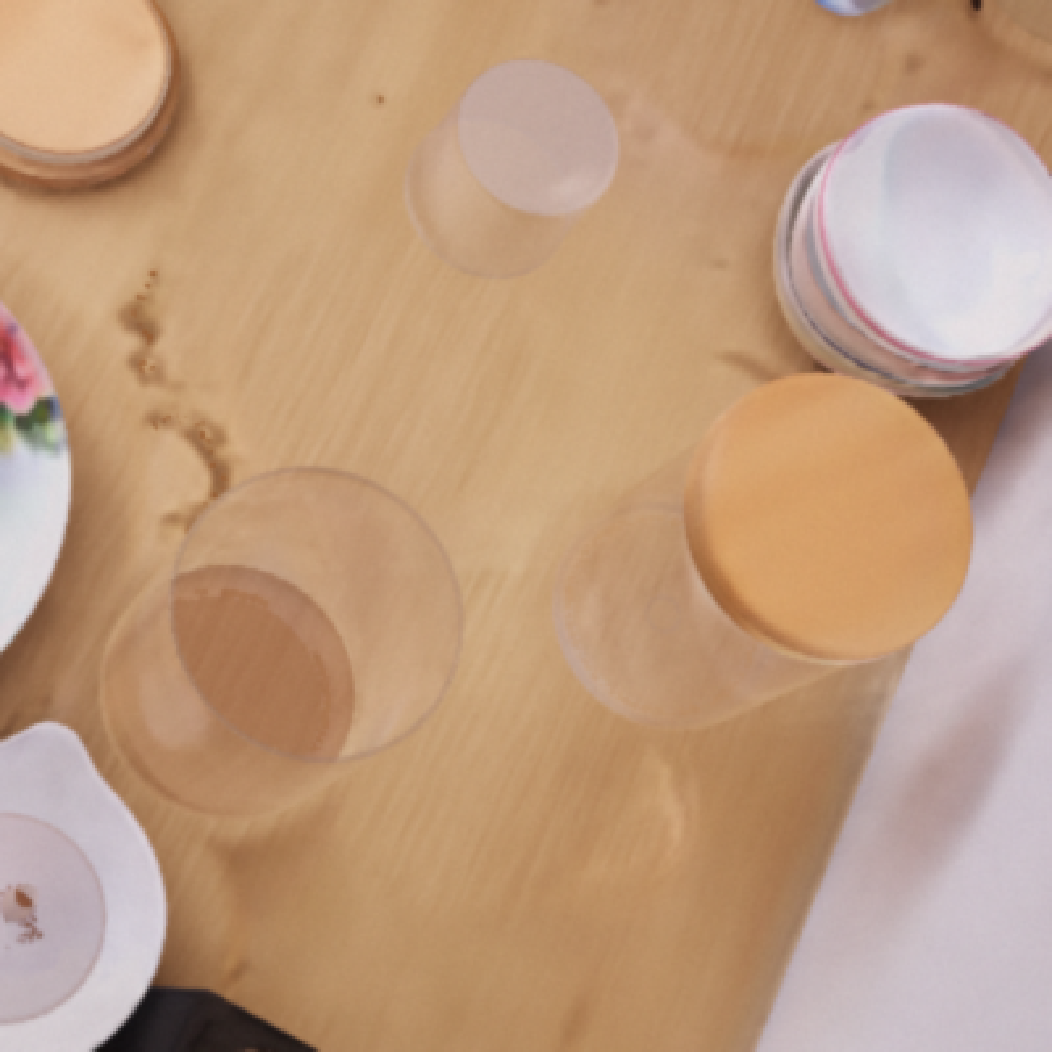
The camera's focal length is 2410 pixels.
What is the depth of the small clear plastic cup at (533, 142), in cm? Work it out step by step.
Physical size ≈ 9.4 cm
Edge pixels: (436, 257), (586, 81)
Size in pixels = √((586 - 436)² + (257 - 81)²) = 231 px
Depth = focal length · physical size / size in pixels = 2410 · 9.4 / 231 = 98.1 cm
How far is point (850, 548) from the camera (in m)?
0.826
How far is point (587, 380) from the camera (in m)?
0.997
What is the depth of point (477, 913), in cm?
93.0
